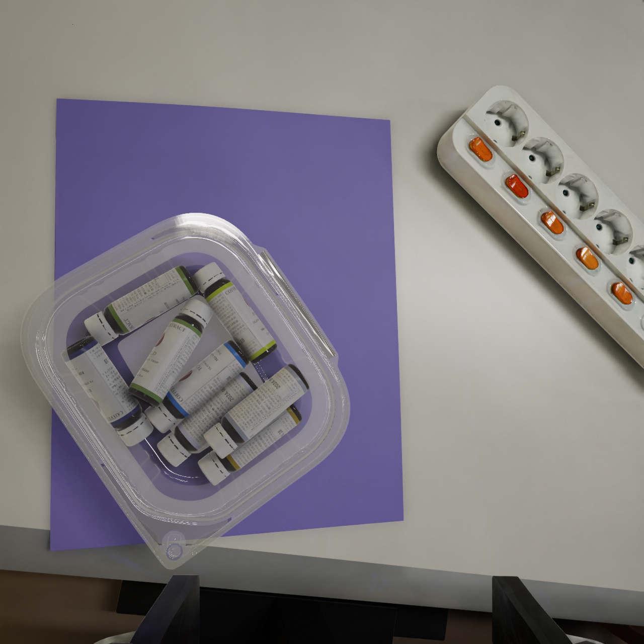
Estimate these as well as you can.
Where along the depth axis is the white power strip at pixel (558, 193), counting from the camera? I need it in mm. The distance between the lens and the white power strip at pixel (558, 193) is 451mm.
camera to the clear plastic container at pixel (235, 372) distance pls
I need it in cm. The camera sees the clear plastic container at pixel (235, 372) at a depth of 33.6cm.
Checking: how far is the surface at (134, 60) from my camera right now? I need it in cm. The distance between the lens and the surface at (134, 60) is 41.0cm.
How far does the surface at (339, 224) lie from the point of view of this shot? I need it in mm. The distance from the camera to the surface at (339, 224) is 429mm.
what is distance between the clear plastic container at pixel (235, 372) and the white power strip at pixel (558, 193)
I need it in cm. distance from the clear plastic container at pixel (235, 372) to the white power strip at pixel (558, 193) is roughly 31.5cm
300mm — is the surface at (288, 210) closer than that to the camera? no
